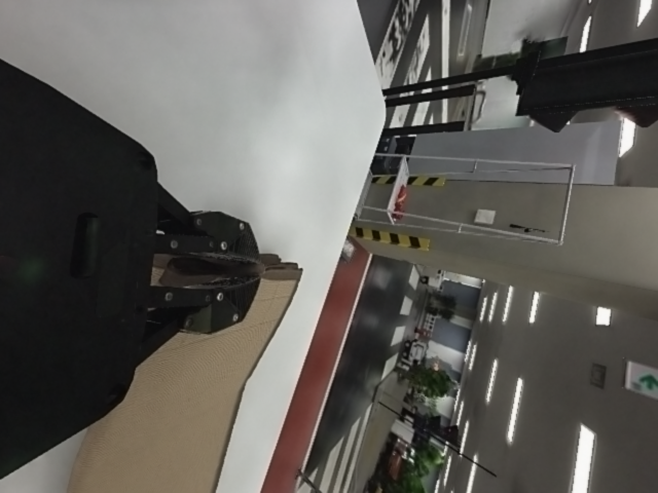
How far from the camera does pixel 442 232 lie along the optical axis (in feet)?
6.059

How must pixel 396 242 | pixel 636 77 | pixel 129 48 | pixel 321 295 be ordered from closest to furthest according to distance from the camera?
pixel 129 48 → pixel 321 295 → pixel 636 77 → pixel 396 242

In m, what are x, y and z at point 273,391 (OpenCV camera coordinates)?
(-0.108, 0.285, 0.413)

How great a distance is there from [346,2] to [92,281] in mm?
522

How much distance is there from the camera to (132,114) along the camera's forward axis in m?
0.172

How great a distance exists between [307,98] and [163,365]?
376 mm

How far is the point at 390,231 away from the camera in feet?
6.784

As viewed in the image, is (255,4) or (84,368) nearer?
(84,368)

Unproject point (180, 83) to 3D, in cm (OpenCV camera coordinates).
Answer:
(-13.7, -15.0, 19.4)

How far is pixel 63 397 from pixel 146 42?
25.0 cm

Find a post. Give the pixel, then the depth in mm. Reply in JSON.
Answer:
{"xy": [394, 131], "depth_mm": 1805}

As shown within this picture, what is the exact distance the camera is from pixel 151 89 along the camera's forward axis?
0.179 metres

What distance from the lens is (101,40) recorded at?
152 mm

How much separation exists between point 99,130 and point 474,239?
2.080m

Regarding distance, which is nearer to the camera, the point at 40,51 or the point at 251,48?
the point at 40,51

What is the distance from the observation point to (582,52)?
107.8 centimetres

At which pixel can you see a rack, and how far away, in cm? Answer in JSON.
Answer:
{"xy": [400, 179], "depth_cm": 188.1}

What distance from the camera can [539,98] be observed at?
3.986ft

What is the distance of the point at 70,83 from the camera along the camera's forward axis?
0.145 metres
